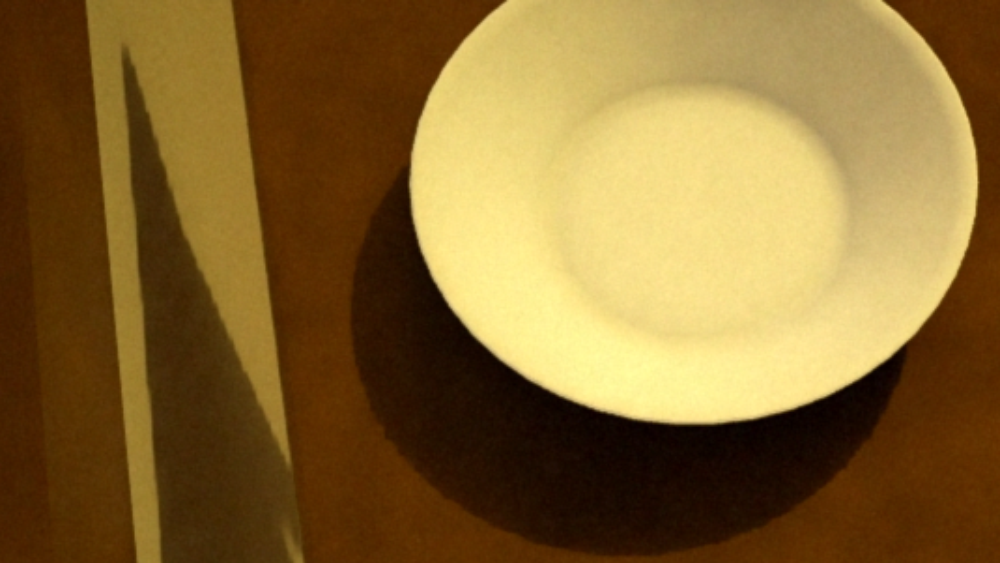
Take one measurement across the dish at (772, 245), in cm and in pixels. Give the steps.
Physical span ≈ 17.4 cm
Opposite edges: (413, 212), (975, 212)
Apparent span = 975 − 413 = 562 px
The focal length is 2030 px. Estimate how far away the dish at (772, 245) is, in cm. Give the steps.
Depth = focal length × physical span / apparent span = 2030 × 17.4 / 562 = 62.9 cm
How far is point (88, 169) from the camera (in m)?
0.38
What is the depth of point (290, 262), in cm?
66.1
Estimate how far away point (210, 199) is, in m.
0.95
